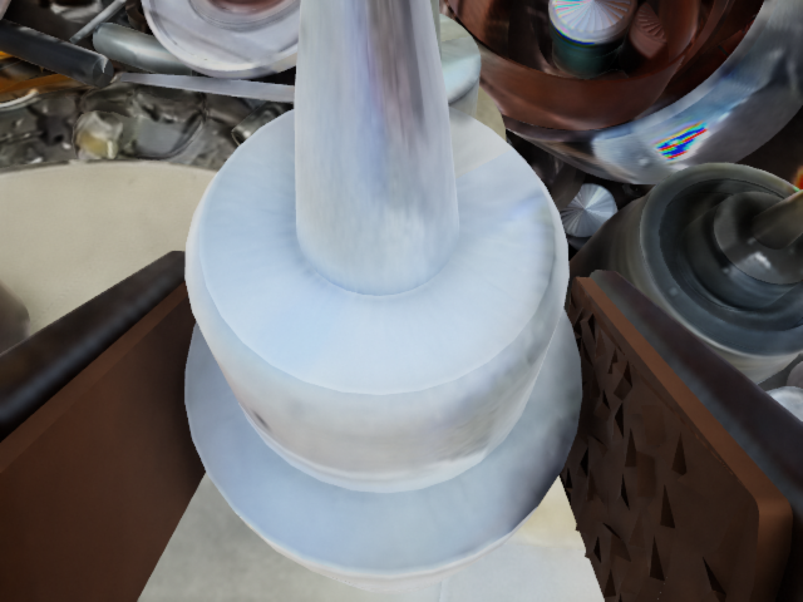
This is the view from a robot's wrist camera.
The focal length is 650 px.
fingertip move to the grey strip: 1.9 in left, then 1.2 in up, then 7.1 in forward
